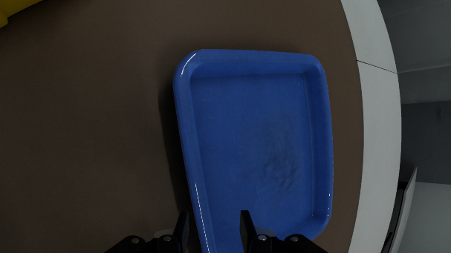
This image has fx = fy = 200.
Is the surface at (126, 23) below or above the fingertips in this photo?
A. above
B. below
A
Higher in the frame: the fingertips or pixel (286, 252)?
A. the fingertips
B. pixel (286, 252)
A
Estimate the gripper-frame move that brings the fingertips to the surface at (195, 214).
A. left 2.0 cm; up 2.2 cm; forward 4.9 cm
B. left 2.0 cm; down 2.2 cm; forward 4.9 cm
B
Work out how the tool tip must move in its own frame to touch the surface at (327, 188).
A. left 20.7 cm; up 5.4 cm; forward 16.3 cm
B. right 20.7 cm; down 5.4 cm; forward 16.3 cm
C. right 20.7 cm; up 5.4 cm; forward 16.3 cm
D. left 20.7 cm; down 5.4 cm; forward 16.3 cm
B
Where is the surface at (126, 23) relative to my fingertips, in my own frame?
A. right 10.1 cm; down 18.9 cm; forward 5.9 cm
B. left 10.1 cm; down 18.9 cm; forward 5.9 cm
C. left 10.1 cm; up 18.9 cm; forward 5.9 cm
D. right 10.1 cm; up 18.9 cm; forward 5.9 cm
C
